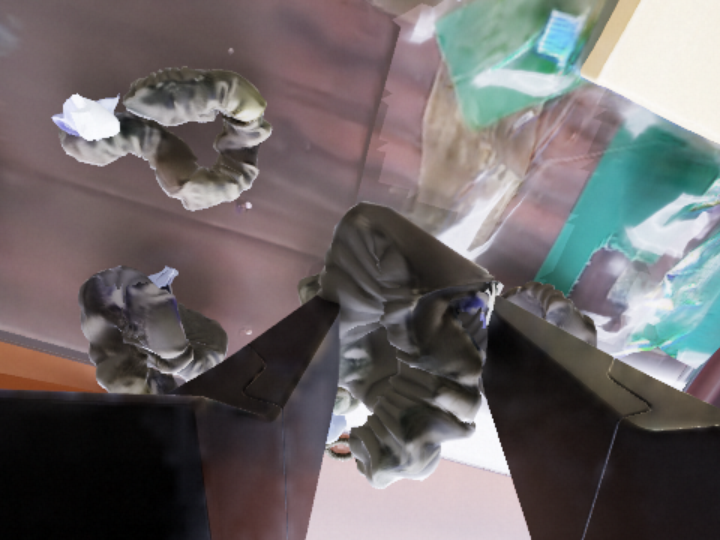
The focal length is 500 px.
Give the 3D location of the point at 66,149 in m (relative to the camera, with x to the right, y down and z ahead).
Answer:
(-0.102, -0.042, 0.173)

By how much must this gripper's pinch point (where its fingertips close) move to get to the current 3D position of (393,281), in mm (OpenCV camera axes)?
(-3, -8, -15)

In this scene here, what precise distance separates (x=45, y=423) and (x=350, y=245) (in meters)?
0.067

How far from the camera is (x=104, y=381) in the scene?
0.181 meters

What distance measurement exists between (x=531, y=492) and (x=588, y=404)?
0.025 m

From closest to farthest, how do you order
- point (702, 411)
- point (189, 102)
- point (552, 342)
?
point (702, 411)
point (552, 342)
point (189, 102)

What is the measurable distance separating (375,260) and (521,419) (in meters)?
0.038

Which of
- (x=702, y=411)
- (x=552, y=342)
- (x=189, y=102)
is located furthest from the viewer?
(x=189, y=102)

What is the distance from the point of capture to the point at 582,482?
6.6 centimetres

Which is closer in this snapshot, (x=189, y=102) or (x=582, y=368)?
(x=582, y=368)

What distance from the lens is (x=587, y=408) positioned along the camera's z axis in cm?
6.4

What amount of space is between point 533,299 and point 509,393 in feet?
0.382

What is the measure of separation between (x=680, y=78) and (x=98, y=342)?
0.219m

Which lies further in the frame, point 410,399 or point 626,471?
point 410,399

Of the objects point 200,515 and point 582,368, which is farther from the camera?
point 582,368

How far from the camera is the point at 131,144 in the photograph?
0.170 meters

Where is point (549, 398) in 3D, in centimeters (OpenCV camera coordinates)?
(2.8, 1.9, 7.4)

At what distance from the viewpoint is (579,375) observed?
6.8 cm

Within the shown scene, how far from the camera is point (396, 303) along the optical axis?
9.4cm

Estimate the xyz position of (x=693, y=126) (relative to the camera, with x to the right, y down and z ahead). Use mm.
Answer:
(108, -46, 162)

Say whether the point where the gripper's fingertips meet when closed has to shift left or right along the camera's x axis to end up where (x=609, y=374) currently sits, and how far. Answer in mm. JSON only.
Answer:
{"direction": "right", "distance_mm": 25}

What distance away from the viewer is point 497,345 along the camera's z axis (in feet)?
0.306

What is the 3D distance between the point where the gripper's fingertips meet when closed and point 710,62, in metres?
0.129

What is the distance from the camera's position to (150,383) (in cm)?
19.4

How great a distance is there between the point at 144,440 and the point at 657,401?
59 millimetres

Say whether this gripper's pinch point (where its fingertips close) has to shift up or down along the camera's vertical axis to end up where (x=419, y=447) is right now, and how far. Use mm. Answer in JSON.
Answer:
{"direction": "down", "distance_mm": 22}

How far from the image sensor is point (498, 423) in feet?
0.306
